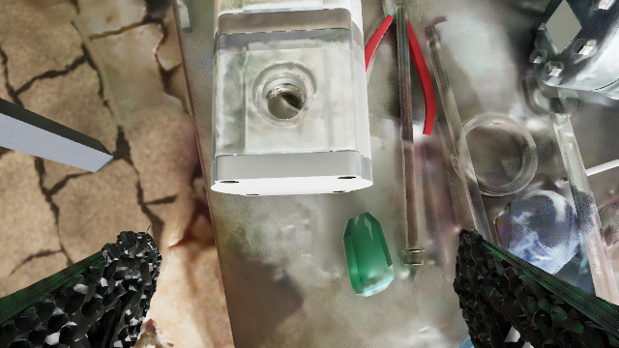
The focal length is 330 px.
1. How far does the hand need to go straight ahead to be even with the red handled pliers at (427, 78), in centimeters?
roughly 18.9 cm
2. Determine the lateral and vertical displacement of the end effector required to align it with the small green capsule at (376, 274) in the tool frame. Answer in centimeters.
4.4 cm right; 9.3 cm down
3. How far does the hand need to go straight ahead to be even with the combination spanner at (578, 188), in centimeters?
roughly 11.8 cm
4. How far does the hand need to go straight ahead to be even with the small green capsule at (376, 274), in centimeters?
roughly 7.4 cm
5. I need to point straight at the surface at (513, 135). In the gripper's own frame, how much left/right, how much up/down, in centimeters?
15.8 cm right; 3.5 cm down
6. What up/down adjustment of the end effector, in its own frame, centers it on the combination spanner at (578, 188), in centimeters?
5.7 cm down
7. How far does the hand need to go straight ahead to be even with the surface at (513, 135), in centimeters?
roughly 16.0 cm
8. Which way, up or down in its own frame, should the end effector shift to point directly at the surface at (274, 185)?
down
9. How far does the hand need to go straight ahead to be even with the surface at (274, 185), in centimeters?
roughly 8.8 cm
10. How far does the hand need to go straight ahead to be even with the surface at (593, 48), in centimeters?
roughly 14.4 cm
